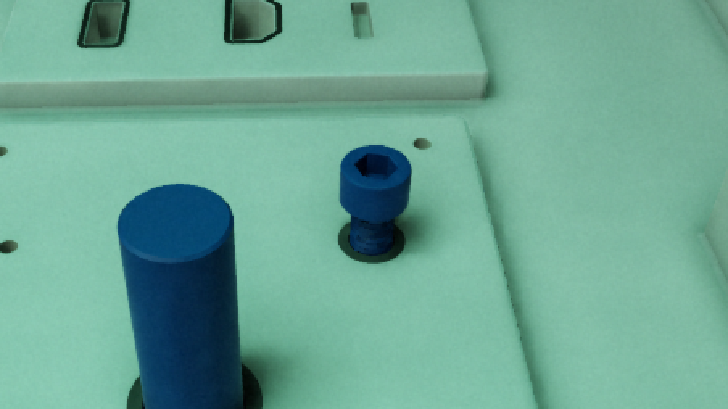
The maximum extent of the small blue bolt is roughly 21 millimeters.
The width of the small blue bolt is 12 millimeters.
The distance between the lens and the blue cylinder at (197, 340) is 147 millimeters.
